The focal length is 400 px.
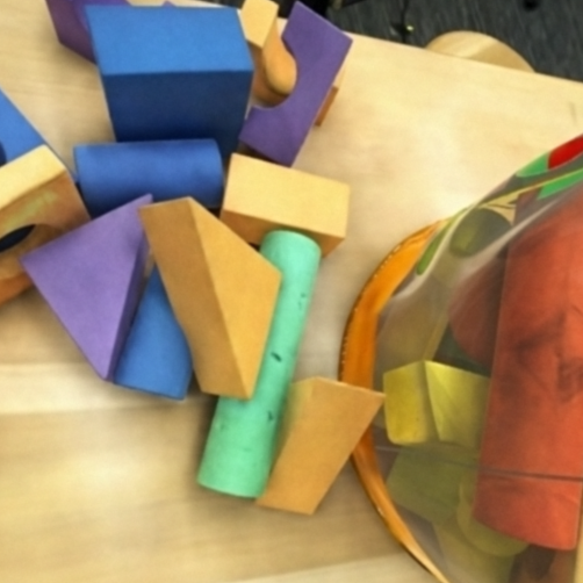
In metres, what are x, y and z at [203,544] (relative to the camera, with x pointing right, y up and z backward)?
(-0.051, -0.148, -0.217)

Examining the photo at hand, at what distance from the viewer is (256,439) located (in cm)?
20.6

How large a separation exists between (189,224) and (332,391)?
102 mm

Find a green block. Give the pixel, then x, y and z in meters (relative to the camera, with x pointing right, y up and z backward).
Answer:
(232, 466), at (-0.031, -0.092, -0.199)

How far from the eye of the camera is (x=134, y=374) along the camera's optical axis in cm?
20.1

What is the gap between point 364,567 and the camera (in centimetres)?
23.7

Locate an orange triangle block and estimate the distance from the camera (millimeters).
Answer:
[223, 274], 193 millimeters

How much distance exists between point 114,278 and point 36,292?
0.198 feet

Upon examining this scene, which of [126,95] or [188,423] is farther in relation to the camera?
[188,423]

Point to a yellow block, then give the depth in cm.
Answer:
[404,408], 20.0 cm

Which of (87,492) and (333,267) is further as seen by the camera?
(333,267)

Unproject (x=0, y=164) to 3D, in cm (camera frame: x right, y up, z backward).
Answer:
(-16.9, 7.1, -24.4)

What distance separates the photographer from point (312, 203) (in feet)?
0.839

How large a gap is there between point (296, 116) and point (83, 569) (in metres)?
0.284

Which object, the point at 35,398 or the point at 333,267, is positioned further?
the point at 333,267

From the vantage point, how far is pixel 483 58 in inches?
34.10

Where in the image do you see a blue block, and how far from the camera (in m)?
[155, 52], 0.208 m

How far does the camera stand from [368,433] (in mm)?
225

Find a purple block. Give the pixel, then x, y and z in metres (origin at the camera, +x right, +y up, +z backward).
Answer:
(113, 247), at (-0.093, 0.021, -0.214)

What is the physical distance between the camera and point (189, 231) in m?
0.183

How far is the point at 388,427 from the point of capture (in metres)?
0.211

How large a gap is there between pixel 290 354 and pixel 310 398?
40mm
